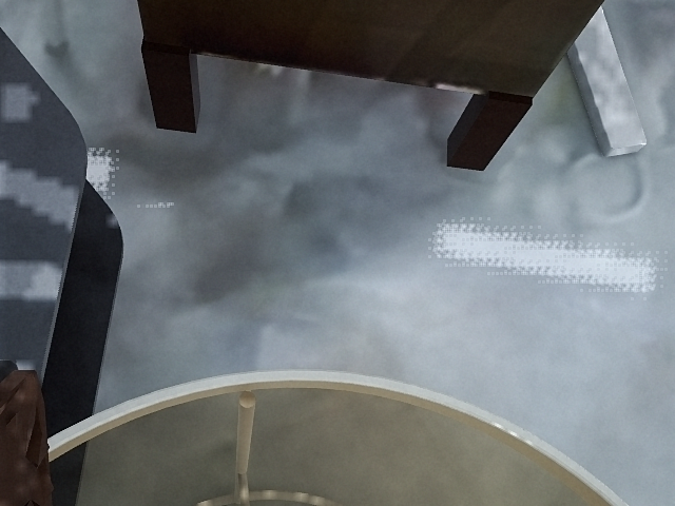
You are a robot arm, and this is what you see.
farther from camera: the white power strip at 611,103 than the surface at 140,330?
Yep.

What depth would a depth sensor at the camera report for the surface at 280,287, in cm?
96.7

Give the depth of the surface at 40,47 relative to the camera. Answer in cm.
103.5

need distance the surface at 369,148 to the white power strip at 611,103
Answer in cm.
37.8

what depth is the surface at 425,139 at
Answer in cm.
107.1

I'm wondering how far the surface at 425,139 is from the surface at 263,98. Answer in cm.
24.4

